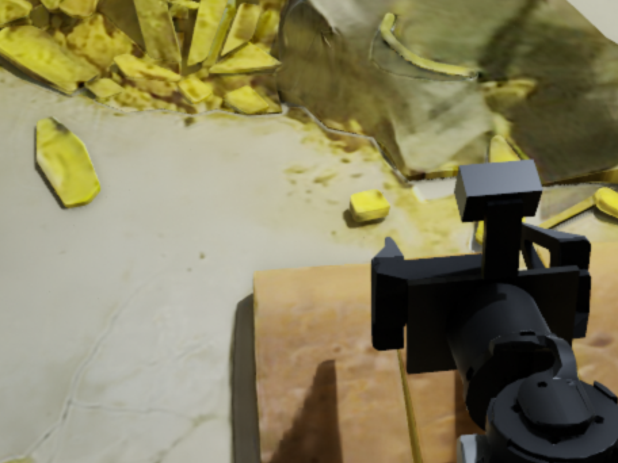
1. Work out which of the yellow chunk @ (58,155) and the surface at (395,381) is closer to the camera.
the surface at (395,381)
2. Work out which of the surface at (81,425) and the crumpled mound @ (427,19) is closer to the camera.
the surface at (81,425)
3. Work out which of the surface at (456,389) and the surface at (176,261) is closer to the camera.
the surface at (456,389)
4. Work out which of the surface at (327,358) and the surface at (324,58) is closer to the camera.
the surface at (327,358)
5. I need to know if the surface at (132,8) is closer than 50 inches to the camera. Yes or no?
yes
